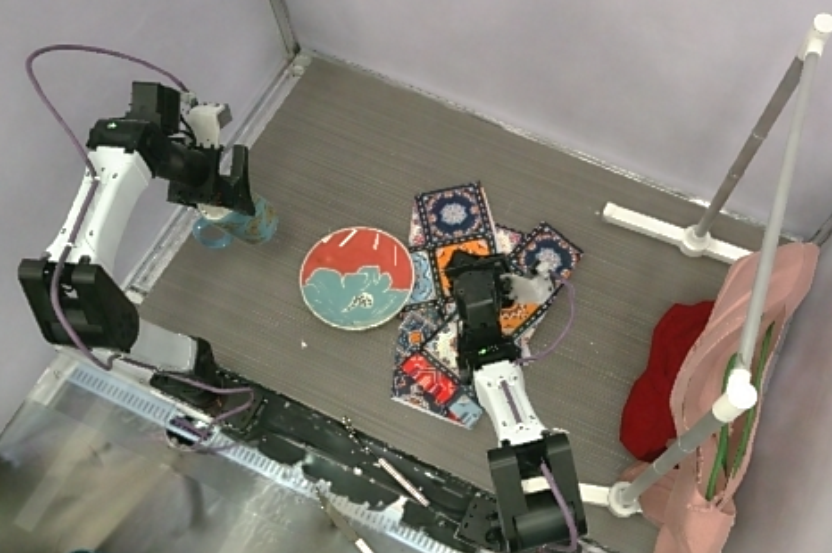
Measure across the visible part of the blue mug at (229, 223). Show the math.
Actual size ≈ 14.6 cm
Endpoints: (193, 233), (276, 211)
Apparent size = √((276 - 193)² + (233 - 211)²) = 86 px
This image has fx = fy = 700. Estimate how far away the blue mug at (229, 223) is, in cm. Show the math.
Distance = focal length · actual size / apparent size = 700 · 14.6 / 86 = 118.8 cm
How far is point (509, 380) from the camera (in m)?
0.890
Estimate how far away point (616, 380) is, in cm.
127.4
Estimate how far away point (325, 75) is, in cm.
150.3
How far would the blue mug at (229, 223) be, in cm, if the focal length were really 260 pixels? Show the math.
Distance = focal length · actual size / apparent size = 260 · 14.6 / 86 = 44.1 cm
